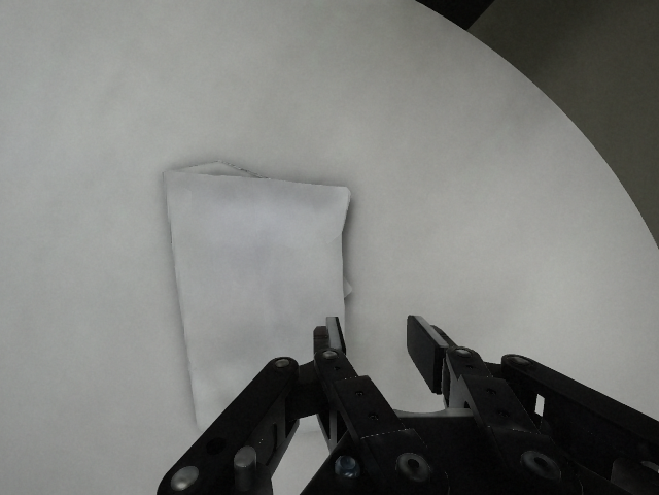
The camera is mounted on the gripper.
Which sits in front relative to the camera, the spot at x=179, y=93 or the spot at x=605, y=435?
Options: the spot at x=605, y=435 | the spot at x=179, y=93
the spot at x=605, y=435
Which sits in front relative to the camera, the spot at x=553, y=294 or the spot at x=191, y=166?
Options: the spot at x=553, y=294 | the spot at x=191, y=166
the spot at x=191, y=166
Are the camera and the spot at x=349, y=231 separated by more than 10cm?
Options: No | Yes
Yes
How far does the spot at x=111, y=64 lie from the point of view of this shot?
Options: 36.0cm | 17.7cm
17.7cm
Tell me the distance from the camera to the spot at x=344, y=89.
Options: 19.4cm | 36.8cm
19.4cm
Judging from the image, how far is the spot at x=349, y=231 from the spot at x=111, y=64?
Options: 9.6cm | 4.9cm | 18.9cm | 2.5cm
18.9cm
